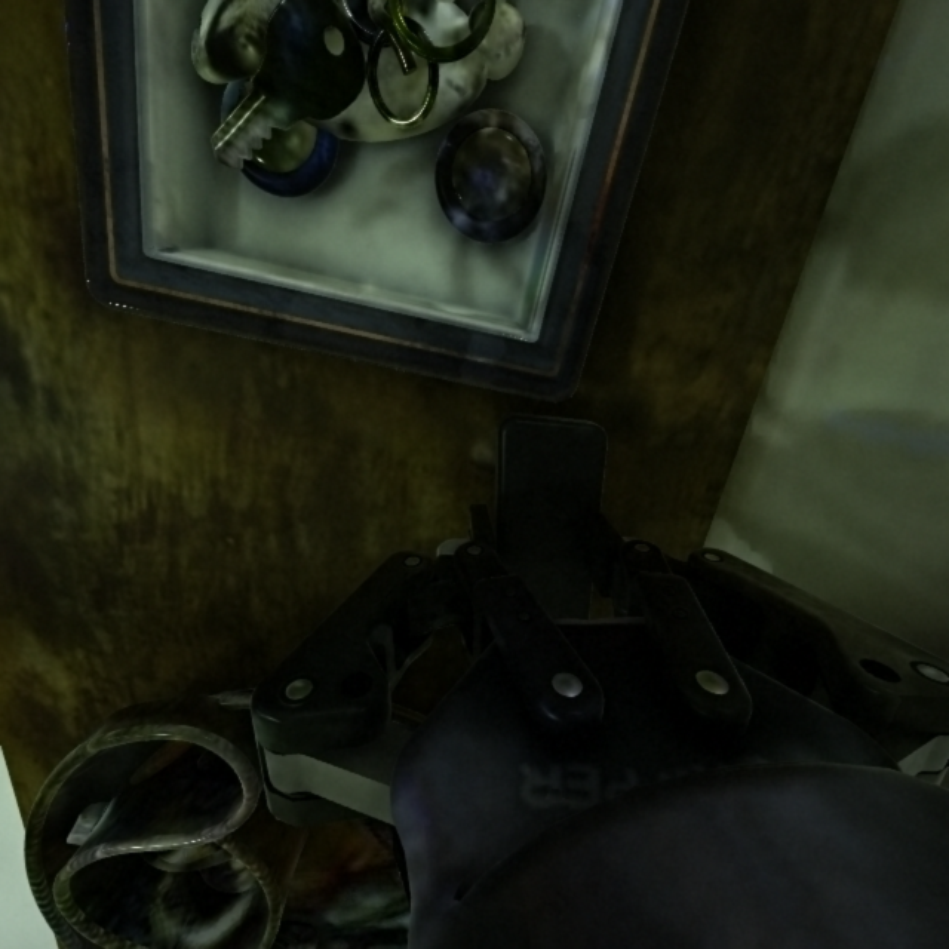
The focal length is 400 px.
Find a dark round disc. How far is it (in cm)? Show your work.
Pixel: (491, 151)
Edge pixels: (434, 175), (547, 175)
Span in pixels = 547 - 434 = 113 px
True span ≈ 3.7 cm
Distance from the camera = focal length * true span / span in pixels = 400 * 3.7 / 113 = 13.1 cm
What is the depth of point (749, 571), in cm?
11.1
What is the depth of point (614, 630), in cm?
9.1
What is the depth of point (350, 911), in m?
0.254
